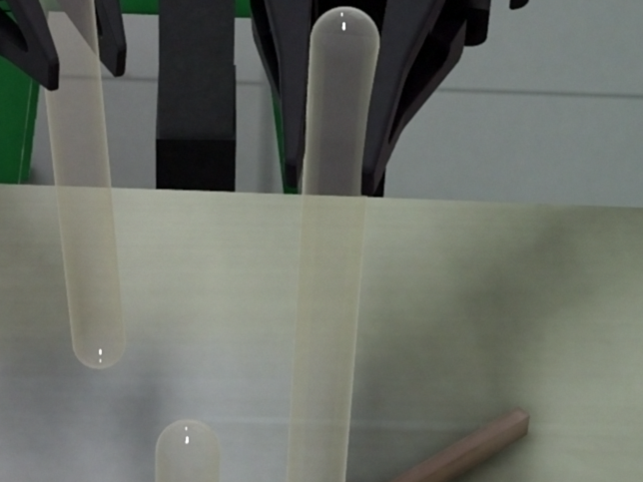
In terms of depth, which comes first from the camera: the clear empty test tube at pixel (318,413) or the wooden test tube holder at pixel (489,437)? -> From the camera's viewpoint, the closer of the clear empty test tube at pixel (318,413) and the wooden test tube holder at pixel (489,437) is the clear empty test tube.
Tell me how far into the scene pixel (605,244) sits, measured from the camera. -> The distance from the camera to pixel (605,244) is 101.9 cm.
Can you tell how far pixel (574,401) is from the camera? -> Pixel (574,401) is at a depth of 93.3 cm.
how much further is pixel (515,112) than pixel (518,344) from the cam -> The distance from the camera to pixel (515,112) exceeds that to pixel (518,344) by 137.2 cm.
Find the real distance, not the image one, between the clear empty test tube at pixel (318,413) and the wooden test tube holder at pixel (489,437). -> Taking depth into account, the clear empty test tube at pixel (318,413) and the wooden test tube holder at pixel (489,437) are 26.3 cm apart.
checking depth order, pixel (503,76) or pixel (471,425) nearer the camera? -> Between pixel (503,76) and pixel (471,425), the one that comes first in depth is pixel (471,425).
Range to pixel (488,346)? -> The distance between the camera and pixel (488,346) comes out to 95.8 cm.
